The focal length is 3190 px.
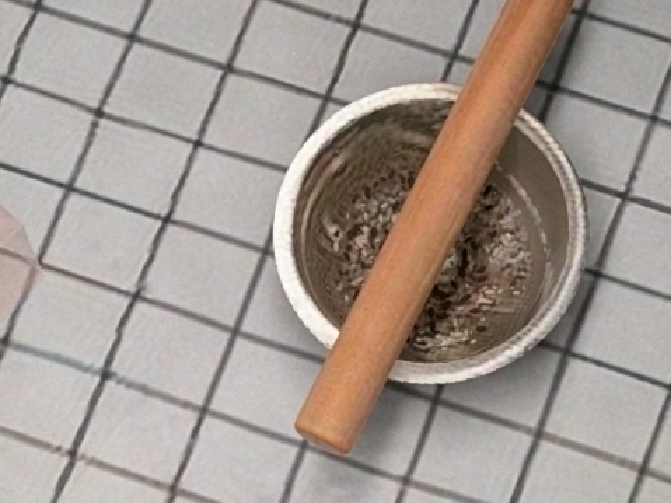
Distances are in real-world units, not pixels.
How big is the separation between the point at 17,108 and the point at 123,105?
5.0 cm

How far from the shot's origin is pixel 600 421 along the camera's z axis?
4.679 ft

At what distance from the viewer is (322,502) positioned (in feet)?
4.672

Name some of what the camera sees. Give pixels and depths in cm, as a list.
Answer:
- wooden stick (510,37): 140.3 cm
- bowl (506,339): 142.2 cm

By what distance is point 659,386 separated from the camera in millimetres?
1429

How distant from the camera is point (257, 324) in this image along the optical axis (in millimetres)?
1450

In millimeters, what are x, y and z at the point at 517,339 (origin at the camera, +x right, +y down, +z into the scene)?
(79, 38, 1388)

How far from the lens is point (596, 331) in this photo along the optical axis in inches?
56.63

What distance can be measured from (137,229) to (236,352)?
0.246 ft

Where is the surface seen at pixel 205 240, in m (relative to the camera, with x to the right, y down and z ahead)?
(-0.060, -0.005, 1.463)

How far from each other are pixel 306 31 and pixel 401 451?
206mm

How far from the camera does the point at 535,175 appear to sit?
4.705 ft

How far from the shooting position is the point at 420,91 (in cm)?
142.4

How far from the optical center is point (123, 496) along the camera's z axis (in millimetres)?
1431

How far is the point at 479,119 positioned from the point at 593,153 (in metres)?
0.091
